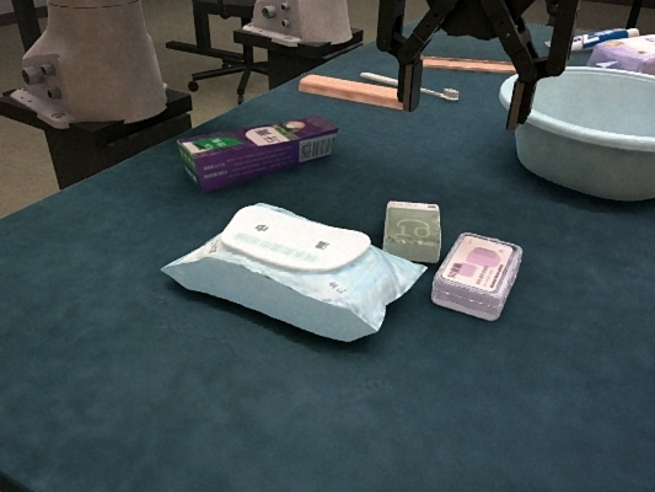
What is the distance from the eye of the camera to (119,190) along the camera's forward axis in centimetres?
64.4

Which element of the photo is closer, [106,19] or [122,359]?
[122,359]

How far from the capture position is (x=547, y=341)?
0.447m

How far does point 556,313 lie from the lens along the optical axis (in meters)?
0.476

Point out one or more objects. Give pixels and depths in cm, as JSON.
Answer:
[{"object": "pink toothbrush case", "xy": [317, 86], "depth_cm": 91.7}, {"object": "green small box", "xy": [411, 235], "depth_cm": 52.6}, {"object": "light blue wet wipes pack", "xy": [270, 258], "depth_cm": 44.0}, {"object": "clear floss pick box", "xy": [473, 282], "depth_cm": 46.7}, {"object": "purple toothpaste box", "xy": [208, 172], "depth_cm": 63.4}, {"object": "light blue basin", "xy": [606, 140], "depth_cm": 57.1}]

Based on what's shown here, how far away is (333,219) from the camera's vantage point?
597mm

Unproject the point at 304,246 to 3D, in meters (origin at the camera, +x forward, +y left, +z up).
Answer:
(0.455, 0.018, 0.000)

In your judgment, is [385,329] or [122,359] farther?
[385,329]

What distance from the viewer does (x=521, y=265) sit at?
53.3 cm

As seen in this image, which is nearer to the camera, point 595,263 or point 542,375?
point 542,375

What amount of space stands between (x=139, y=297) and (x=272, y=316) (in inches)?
4.54

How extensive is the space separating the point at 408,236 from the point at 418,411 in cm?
18.1

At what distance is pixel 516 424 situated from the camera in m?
0.379

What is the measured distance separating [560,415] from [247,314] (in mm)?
242

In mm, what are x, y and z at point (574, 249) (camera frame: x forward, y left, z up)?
(557, -237, -3)

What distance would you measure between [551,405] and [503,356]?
52mm

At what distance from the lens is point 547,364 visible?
1.397 ft

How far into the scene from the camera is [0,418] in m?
0.380
